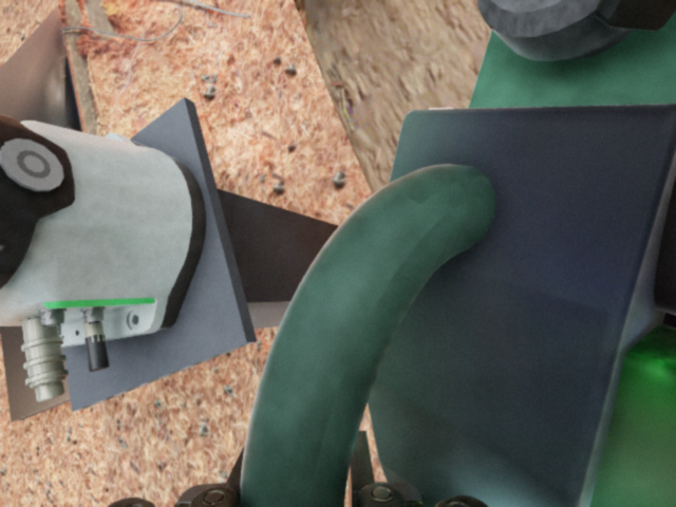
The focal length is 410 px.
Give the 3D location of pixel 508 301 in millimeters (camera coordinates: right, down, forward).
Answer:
(50, 14, 123)

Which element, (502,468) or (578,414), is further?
(502,468)

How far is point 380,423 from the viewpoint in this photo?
17.8 cm

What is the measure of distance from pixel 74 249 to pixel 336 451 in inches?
9.66

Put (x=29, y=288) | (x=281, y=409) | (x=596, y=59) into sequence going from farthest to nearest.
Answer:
(x=29, y=288), (x=596, y=59), (x=281, y=409)

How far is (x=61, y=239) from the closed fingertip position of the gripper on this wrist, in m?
0.215

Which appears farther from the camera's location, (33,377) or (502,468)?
(33,377)

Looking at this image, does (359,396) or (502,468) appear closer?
(359,396)

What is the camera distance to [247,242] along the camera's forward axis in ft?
1.501

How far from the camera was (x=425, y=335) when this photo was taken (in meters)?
0.146

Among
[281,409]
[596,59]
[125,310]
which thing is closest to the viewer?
[281,409]

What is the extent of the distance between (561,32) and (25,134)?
11.32 inches

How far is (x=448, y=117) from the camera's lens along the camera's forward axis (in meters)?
0.142

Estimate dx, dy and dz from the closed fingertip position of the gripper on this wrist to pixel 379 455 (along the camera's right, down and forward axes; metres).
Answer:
(0.030, 0.020, 0.043)

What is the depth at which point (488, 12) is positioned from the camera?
5.53 inches

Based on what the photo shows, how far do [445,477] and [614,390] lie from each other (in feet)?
0.252

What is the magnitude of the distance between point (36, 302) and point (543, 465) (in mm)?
298

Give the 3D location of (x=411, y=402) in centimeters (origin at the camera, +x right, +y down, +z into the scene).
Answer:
(2.7, 5.5, 15.4)

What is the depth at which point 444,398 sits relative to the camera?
142mm

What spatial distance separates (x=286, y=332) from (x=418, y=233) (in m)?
0.042

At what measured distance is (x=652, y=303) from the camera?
0.117 metres

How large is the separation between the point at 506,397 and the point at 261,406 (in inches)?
2.89

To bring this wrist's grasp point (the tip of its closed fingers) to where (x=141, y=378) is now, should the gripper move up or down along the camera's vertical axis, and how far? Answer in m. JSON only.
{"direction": "down", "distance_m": 0.037}

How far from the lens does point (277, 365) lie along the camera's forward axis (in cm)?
10.2

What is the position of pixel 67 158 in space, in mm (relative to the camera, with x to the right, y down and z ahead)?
(-174, -61, 267)

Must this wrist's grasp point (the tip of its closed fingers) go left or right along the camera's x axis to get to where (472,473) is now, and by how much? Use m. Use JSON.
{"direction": "right", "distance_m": 0.057}

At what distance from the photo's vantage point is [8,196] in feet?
0.755
